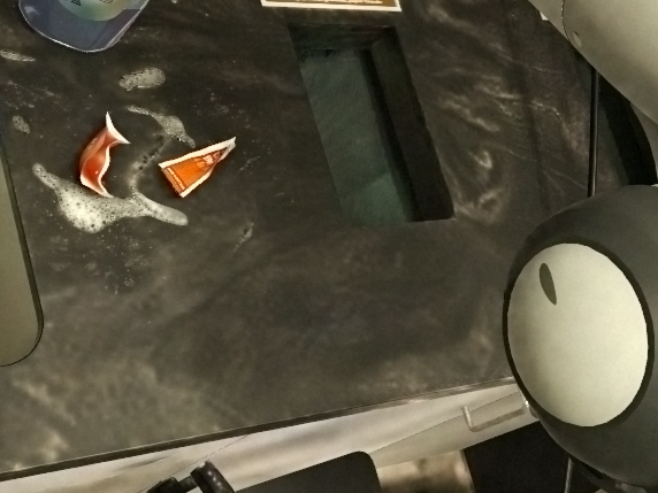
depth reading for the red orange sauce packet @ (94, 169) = 101 cm
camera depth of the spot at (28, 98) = 101 cm
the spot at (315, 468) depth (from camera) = 115 cm
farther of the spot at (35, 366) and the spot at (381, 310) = The spot at (381, 310)
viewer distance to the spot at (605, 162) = 138 cm
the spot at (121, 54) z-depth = 108 cm
